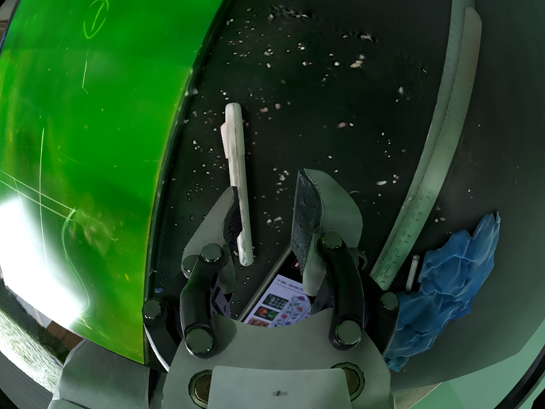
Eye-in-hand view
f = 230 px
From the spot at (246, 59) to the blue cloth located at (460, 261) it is 0.313 meters.
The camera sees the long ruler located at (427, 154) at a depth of 0.181 meters.
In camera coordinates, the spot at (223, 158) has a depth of 0.178 meters.
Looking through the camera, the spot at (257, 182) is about 0.185 meters away.
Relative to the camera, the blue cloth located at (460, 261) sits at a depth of 0.216 meters.
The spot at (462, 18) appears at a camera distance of 0.133 meters.
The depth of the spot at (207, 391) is 0.050 meters.
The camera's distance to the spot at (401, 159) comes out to 0.185 meters.
